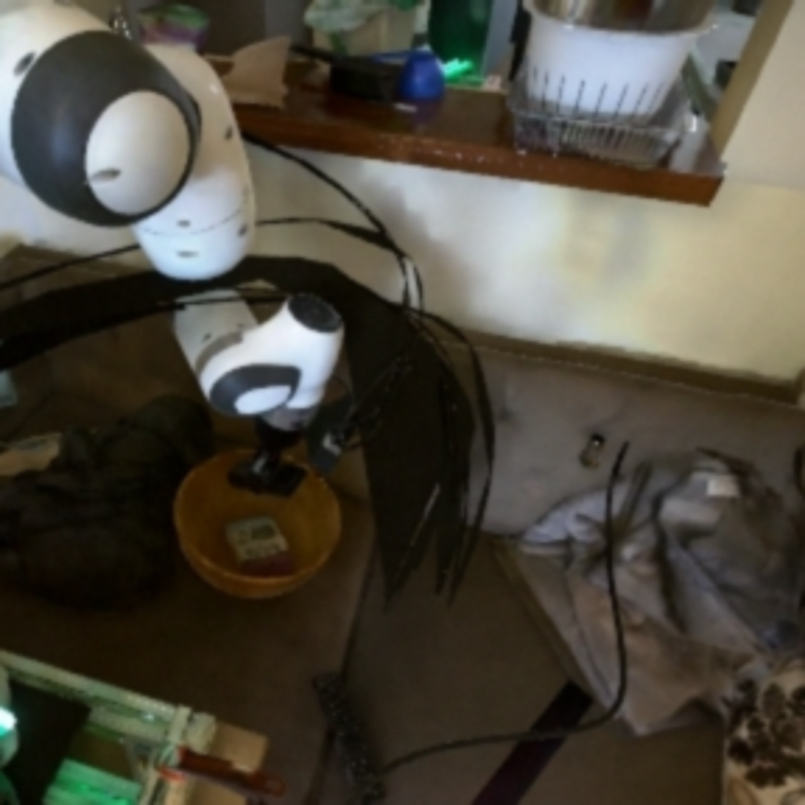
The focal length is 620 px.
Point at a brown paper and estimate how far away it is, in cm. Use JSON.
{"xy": [266, 74], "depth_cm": 104.5}
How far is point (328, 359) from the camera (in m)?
0.740
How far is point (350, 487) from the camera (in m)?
1.237
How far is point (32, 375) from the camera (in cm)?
133.7
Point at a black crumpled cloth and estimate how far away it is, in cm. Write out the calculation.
Pixel: (68, 526)
Edge pixels: (57, 603), (118, 422)
Apparent span = √((118 - 57)² + (603 - 422)²) = 191 px
Real span ≈ 31.7 cm
Distance from the camera = focal length × real span / apparent span = 620 × 31.7 / 191 = 102.9 cm
